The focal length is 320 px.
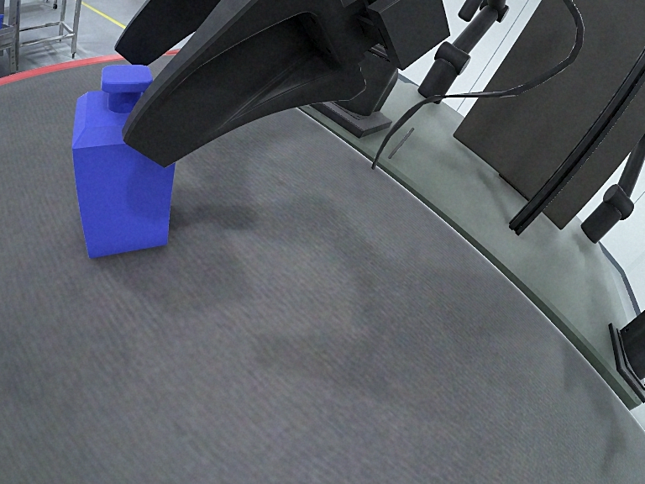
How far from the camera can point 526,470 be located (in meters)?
0.149

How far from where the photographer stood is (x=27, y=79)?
0.204 metres

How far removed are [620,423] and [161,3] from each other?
1.829 ft

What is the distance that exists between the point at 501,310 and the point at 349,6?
274 millimetres

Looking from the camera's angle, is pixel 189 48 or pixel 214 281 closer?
pixel 189 48

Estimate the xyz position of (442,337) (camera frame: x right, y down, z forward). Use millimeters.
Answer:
(82, 66, 204)

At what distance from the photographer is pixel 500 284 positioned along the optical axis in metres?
0.284

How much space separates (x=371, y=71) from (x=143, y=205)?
32.8cm

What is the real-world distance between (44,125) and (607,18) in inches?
30.26

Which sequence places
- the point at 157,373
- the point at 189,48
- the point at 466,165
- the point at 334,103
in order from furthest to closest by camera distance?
the point at 466,165 > the point at 334,103 > the point at 157,373 > the point at 189,48

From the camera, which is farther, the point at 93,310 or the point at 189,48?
the point at 93,310

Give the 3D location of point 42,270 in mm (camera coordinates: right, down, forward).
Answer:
(-143, 15, 120)

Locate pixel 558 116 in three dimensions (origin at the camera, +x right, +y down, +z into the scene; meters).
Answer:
(0.414, -0.221, 0.429)

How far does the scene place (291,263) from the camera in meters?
0.196

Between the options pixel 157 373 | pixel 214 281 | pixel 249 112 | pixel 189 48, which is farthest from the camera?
pixel 214 281

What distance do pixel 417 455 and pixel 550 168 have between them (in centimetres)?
55.8

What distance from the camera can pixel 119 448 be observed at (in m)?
0.091

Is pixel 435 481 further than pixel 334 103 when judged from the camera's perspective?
No

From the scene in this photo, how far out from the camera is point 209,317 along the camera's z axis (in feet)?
0.491

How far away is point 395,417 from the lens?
0.151 meters

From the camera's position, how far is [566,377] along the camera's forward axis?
0.231m

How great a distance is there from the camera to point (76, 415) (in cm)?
9.0

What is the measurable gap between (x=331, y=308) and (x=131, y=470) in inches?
5.33
